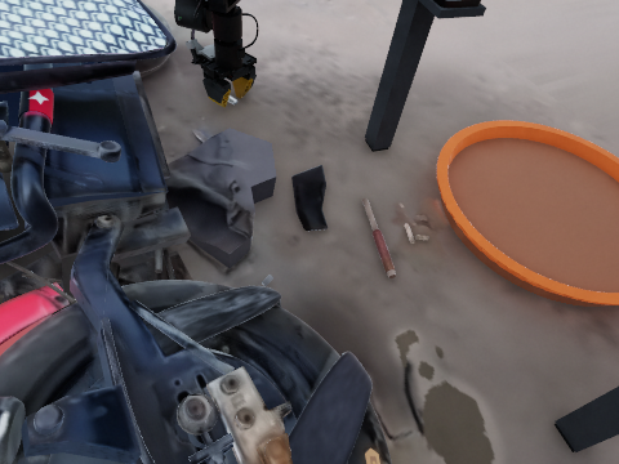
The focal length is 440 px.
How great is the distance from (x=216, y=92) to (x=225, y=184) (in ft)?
0.872

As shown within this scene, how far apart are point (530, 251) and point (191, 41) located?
2.553 feet

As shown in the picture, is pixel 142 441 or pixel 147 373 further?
pixel 147 373

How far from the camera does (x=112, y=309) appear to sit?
15.19 inches

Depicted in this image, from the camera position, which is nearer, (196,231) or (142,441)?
(142,441)

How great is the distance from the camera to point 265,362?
1.481 feet

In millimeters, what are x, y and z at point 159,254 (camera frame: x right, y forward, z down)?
(-190, 559, 29)

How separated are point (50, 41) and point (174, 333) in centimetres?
36.6

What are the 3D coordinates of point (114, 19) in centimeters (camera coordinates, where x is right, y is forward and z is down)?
(-23.8, 53.7, -25.8)

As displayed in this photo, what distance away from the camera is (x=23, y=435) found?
0.927 feet

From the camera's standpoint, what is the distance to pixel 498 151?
3.129ft

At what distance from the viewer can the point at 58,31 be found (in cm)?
50.8

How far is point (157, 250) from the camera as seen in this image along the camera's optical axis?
56.2cm

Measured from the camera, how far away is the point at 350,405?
42.3 cm

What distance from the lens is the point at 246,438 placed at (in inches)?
12.84

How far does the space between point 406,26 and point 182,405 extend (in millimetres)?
679

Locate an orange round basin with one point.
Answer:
(566, 251)

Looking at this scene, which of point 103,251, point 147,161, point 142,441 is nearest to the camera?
point 142,441
